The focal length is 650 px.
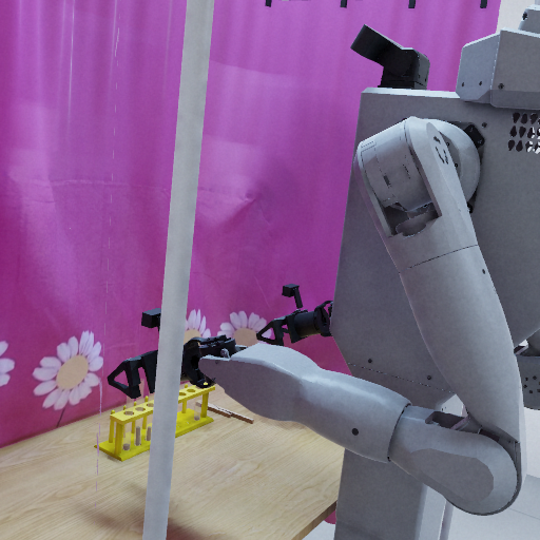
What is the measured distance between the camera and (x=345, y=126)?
1674mm

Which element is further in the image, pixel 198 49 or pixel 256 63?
pixel 256 63

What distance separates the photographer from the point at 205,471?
4.344 ft

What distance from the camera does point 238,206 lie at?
179.3 centimetres

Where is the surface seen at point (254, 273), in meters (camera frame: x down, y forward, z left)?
(0.010, 1.835, 0.043)

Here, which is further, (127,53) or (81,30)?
(127,53)

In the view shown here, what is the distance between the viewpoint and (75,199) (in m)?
1.351

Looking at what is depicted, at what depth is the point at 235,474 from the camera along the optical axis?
4.362 feet

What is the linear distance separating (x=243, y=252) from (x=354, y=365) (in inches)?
30.39

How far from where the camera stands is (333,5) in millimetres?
1639

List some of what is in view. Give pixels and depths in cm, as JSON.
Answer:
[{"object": "wooden test tube holder", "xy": [213, 407], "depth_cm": 162.0}]

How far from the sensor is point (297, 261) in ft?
5.823

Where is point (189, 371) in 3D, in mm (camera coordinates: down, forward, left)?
(171, 1088, 136)

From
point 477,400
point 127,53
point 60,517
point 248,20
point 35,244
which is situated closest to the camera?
point 477,400

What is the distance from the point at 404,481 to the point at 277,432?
0.491 meters

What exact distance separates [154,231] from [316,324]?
0.450 metres

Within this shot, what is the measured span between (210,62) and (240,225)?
44.4 cm

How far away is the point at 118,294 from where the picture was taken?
4.956 ft
